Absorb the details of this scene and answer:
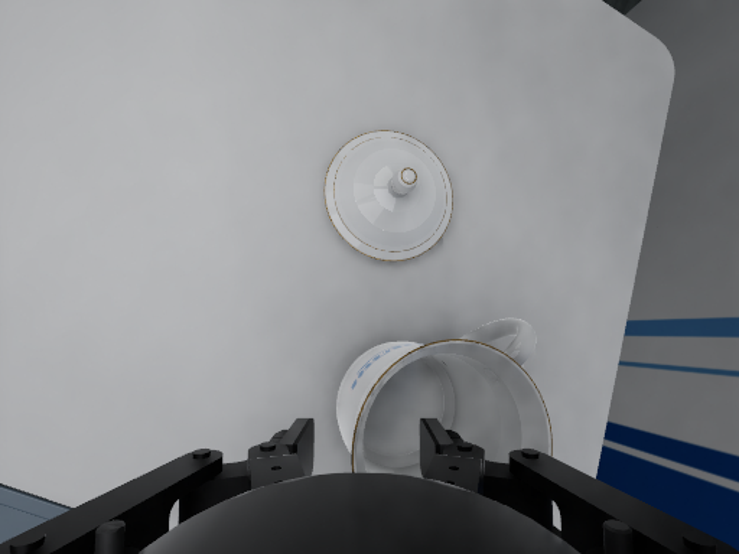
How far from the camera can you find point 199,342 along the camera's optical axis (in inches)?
9.47

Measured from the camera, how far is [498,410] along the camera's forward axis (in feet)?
0.677

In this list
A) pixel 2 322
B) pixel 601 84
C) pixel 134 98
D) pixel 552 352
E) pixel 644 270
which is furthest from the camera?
pixel 644 270

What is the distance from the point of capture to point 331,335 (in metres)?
0.258

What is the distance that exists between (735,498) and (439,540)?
23.08 inches

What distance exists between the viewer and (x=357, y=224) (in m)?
0.258

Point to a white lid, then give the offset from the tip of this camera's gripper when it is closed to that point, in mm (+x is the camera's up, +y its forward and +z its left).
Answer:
(371,186), offset (126, 90, -2)

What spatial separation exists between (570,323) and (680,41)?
1052 mm

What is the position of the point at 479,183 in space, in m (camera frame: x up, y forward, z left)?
(0.068, 0.293, -0.081)

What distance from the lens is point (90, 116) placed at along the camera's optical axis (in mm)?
239

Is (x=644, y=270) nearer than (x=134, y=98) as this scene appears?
No

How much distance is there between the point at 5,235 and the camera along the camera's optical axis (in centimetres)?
22.3

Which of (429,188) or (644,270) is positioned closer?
(429,188)

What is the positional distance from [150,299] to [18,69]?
0.153 m

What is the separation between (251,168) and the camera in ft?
0.844

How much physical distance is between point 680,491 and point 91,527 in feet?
2.005

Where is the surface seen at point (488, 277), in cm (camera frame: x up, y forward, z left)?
(-0.1, 28.7, -8.5)

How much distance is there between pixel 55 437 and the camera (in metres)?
0.220
